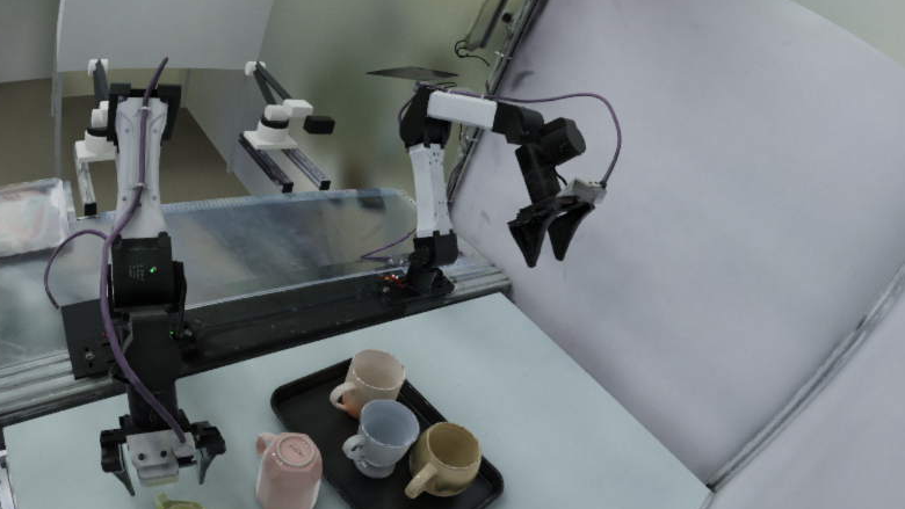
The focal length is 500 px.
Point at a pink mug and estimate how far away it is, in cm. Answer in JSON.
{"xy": [283, 499], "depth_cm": 56.1}
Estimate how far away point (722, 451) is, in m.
0.989
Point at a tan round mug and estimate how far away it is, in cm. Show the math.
Location: (446, 457)
Edges: (440, 496), (450, 422)
Size in the image = √((450 − 440)² + (496 − 422)²) = 75 px
True size ≈ 11.1 cm
Depth = focal length × true size ÷ size in the image = 500 × 11.1 ÷ 75 = 74.0 cm
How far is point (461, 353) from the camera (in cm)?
101.3
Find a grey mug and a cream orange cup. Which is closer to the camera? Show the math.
Grey mug: pixel (390, 420), depth ≈ 72.0 cm
Cream orange cup: pixel (388, 370), depth ≈ 80.6 cm
Compare the depths: 72.0 < 80.6
Answer: grey mug
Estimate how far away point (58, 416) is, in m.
0.537
